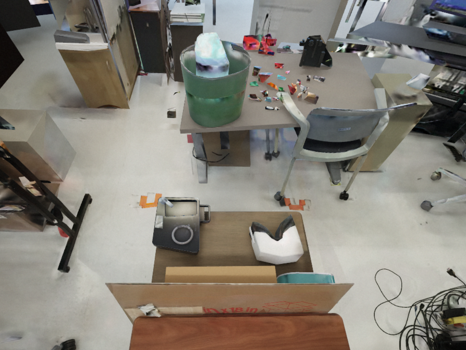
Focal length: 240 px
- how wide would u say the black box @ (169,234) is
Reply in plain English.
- The span of the black box @ (169,234) from edge to edge is 7.0 inches.
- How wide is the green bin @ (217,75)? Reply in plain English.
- From the image, the width of the green bin @ (217,75) is estimated at 12.9 inches.
